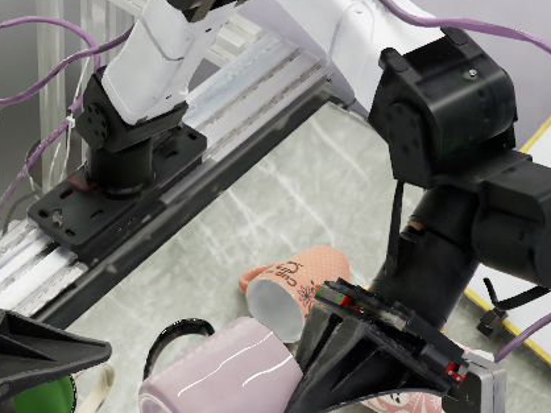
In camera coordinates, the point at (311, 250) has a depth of 1.3 m.
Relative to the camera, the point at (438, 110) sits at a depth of 0.9 m.
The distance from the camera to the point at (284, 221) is 1.4 m.
